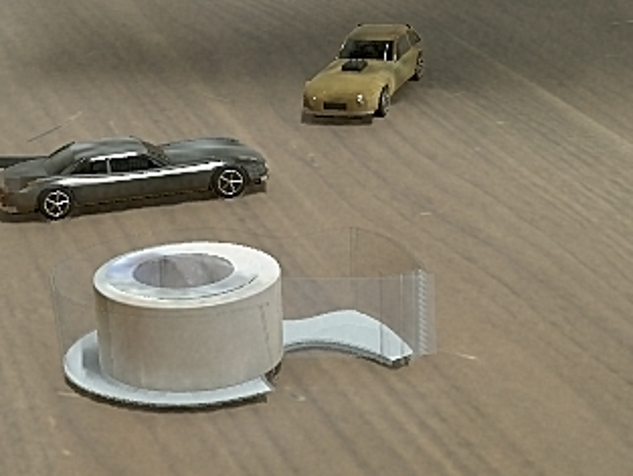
[INFO] distance from the dark silver toy car at (170, 173) to the yellow toy car at (358, 75) (cm): 11
[INFO] distance between pixel (35, 456) and pixel (223, 199) (cm): 17
[INFO] 3D dist pixel (534, 389) to pixel (334, 124) (cm): 22
[INFO] pixel (223, 199) depth value (cm): 53
[INFO] depth reading for the dark silver toy car at (170, 173) (cm): 52
[INFO] the yellow toy car at (358, 75) depth from viewpoint (cm): 61
